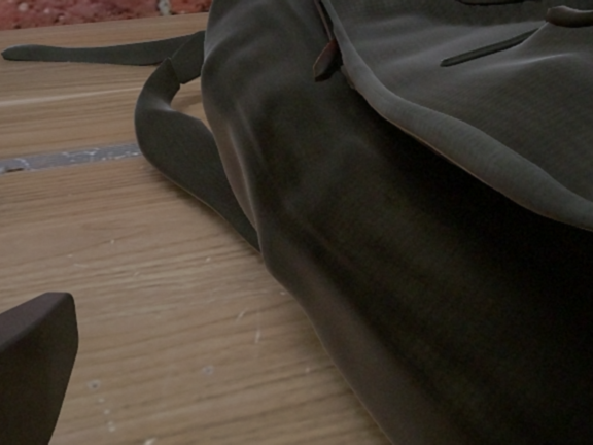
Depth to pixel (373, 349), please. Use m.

0.188 metres

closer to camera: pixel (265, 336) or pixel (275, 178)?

pixel (275, 178)

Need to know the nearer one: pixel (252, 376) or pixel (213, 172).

pixel (252, 376)

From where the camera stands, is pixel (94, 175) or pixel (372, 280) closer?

pixel (372, 280)

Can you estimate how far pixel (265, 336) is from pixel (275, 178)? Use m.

0.092 metres

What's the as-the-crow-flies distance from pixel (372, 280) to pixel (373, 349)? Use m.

0.022 metres

